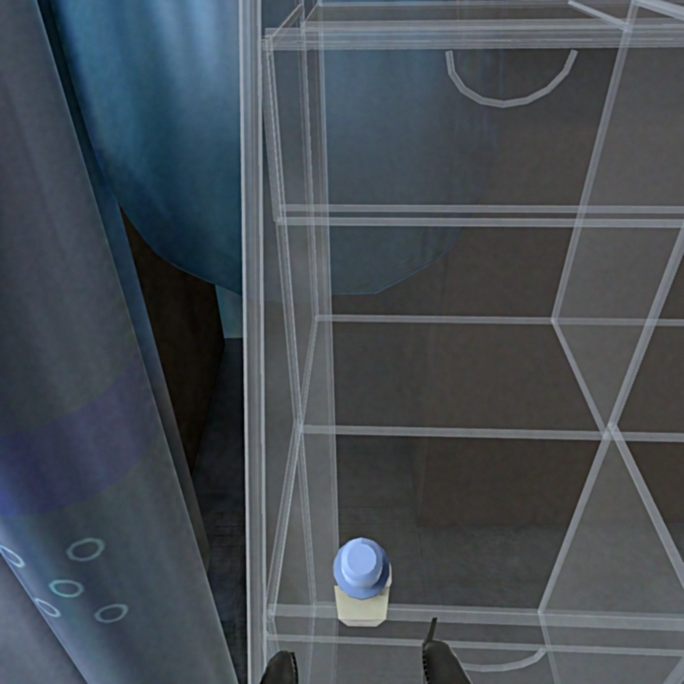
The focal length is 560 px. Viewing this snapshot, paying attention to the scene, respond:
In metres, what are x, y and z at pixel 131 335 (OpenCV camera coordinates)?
(-0.068, -0.002, 0.183)

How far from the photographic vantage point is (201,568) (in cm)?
26.5

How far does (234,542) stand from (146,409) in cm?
28.8

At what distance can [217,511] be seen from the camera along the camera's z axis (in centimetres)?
47.1

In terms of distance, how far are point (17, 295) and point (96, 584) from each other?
120 mm

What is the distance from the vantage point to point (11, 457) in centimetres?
16.1

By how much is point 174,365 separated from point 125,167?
0.786 feet

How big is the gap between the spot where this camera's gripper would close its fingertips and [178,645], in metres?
0.196

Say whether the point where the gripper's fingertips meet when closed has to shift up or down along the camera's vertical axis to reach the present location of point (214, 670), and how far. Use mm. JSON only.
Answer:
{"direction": "down", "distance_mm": 117}

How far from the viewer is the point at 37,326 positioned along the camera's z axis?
145 millimetres

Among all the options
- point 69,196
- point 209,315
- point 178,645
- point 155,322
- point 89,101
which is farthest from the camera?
point 209,315

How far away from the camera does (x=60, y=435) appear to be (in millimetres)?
164

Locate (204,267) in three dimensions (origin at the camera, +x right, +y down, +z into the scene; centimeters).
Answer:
(-6.5, -3.5, 26.5)

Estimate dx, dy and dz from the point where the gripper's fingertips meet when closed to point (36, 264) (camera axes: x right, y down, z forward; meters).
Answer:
(-0.078, -0.073, 0.046)

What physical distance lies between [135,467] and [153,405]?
2.3 cm

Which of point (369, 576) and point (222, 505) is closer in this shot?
point (369, 576)

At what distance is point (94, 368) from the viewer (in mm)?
164

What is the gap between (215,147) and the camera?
231 millimetres

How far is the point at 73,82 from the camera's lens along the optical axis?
0.224 meters

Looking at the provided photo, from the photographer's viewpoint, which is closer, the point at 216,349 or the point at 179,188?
the point at 179,188

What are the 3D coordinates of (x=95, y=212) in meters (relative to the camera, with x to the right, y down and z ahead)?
(-0.069, -0.036, 0.159)

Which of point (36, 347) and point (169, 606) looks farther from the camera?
point (169, 606)

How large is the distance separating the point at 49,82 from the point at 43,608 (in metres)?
0.190

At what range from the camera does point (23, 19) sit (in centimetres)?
12.3

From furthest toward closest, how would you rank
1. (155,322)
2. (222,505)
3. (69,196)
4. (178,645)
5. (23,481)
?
(222,505) → (155,322) → (178,645) → (23,481) → (69,196)

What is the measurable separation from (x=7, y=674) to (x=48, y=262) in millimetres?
245
